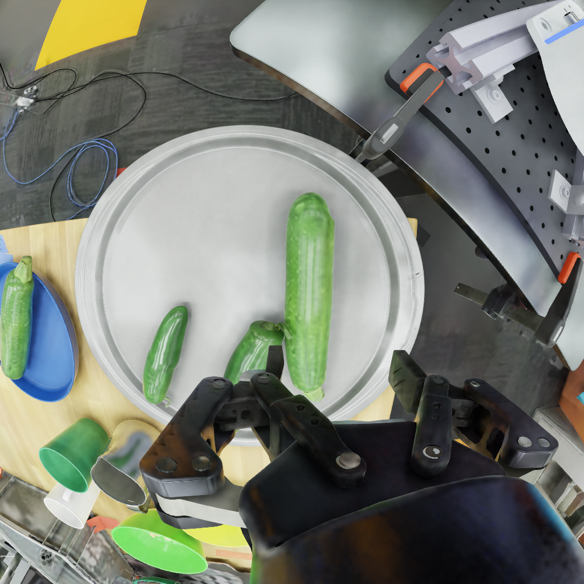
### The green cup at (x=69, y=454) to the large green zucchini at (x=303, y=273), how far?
0.327 metres

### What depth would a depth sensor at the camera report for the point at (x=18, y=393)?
0.298 metres

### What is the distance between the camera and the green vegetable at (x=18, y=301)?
0.218 metres

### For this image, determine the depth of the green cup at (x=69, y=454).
0.230 metres

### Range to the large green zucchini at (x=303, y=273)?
0.227 metres

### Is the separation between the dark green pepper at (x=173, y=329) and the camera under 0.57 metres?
Yes

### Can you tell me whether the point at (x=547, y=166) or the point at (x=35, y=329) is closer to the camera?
The point at (x=547, y=166)

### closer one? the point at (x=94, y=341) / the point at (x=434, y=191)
The point at (x=434, y=191)

